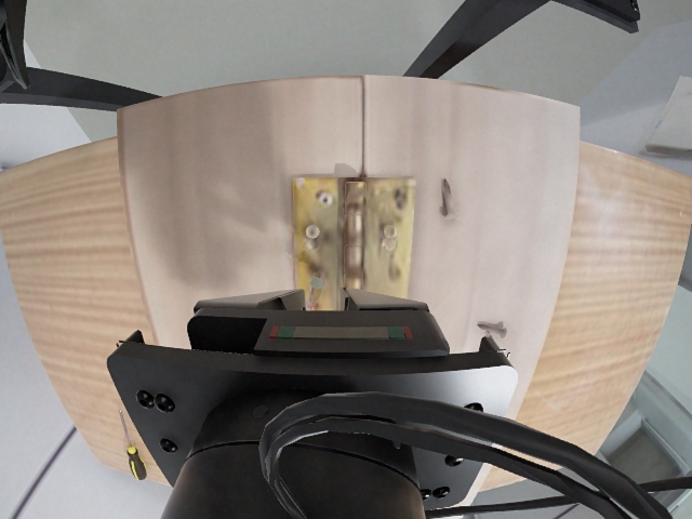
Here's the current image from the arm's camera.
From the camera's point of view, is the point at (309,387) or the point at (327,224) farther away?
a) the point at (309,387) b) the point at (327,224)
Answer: b
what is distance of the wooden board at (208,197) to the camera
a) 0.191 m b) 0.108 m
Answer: a
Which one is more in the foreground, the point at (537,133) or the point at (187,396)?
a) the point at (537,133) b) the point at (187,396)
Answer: b
